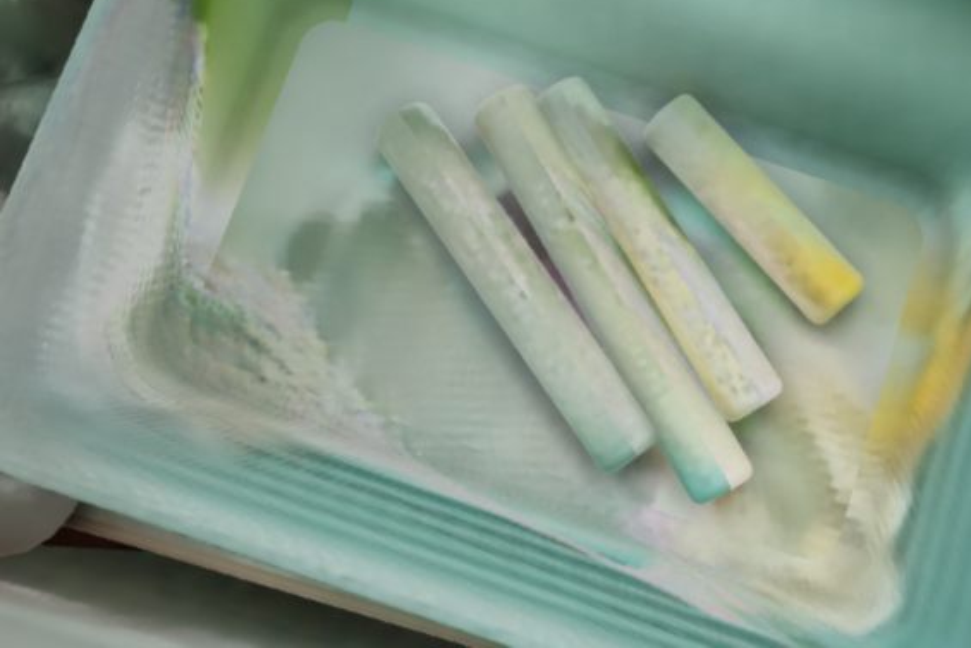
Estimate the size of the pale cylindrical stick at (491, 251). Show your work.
Real size: about 14.4 cm
Endpoints: (395, 112), (634, 456)
Apparent size = sqrt((634 - 395)^2 + (456 - 112)^2) = 419 px
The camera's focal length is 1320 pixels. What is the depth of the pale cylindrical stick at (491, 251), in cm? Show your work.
Depth = focal length * real size / apparent size = 1320 * 14.4 / 419 = 45.4 cm
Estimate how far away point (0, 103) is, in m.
0.44
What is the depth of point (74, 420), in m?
0.40
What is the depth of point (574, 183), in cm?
45.5
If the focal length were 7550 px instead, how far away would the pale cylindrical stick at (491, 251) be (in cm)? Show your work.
Depth = focal length * real size / apparent size = 7550 * 14.4 / 419 = 259.5 cm
